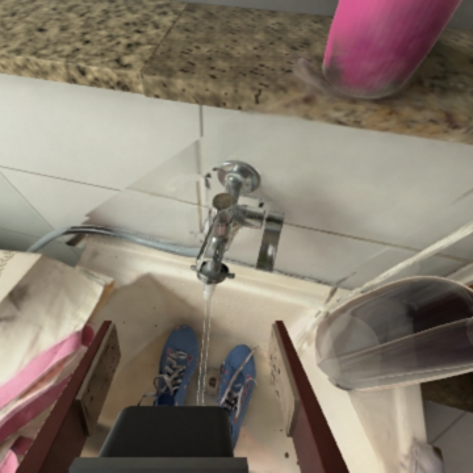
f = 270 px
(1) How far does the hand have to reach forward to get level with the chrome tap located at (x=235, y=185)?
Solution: 18.9 cm.
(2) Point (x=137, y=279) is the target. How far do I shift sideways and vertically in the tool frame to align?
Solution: 12.4 cm to the left, then 17.6 cm down.
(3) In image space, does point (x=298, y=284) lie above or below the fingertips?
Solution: Above.
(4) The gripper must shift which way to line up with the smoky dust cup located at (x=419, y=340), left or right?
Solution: Right.
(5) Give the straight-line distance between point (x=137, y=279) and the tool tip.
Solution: 38.7 cm.
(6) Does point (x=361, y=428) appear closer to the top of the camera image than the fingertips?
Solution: No.
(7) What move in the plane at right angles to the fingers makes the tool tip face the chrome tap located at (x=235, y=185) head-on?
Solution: 3.7 cm to the right, then 3.1 cm up.
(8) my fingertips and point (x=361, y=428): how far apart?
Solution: 39.7 cm.
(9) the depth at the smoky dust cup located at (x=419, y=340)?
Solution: 22.3 cm.
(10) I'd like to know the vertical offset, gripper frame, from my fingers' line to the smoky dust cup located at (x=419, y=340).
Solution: 6.7 cm down.
